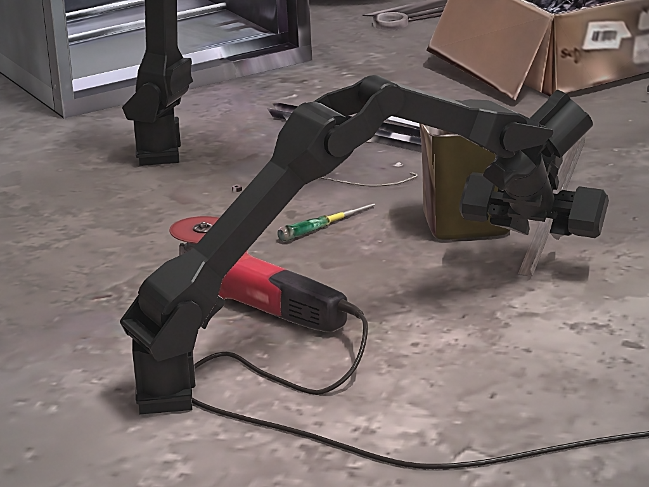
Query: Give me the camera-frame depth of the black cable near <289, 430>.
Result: 2.07 m.
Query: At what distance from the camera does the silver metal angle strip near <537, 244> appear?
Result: 2.49 m.
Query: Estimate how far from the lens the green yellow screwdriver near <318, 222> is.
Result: 2.57 m.
